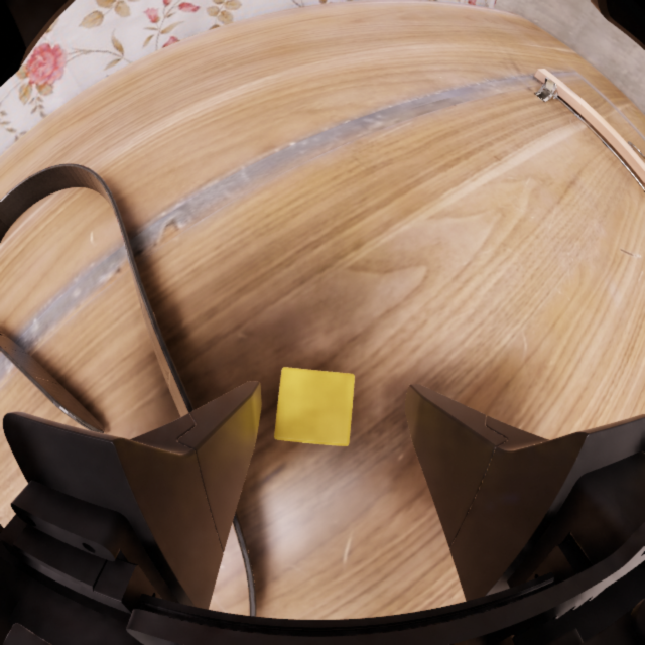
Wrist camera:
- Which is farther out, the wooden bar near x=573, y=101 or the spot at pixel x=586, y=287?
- the wooden bar near x=573, y=101
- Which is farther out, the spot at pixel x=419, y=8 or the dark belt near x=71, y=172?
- the spot at pixel x=419, y=8
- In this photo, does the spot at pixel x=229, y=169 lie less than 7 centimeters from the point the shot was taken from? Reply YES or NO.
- NO
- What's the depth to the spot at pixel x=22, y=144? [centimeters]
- 18.1 centimeters
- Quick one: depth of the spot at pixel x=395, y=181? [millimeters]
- 165 millimeters
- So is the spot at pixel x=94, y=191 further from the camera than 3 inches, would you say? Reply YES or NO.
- YES
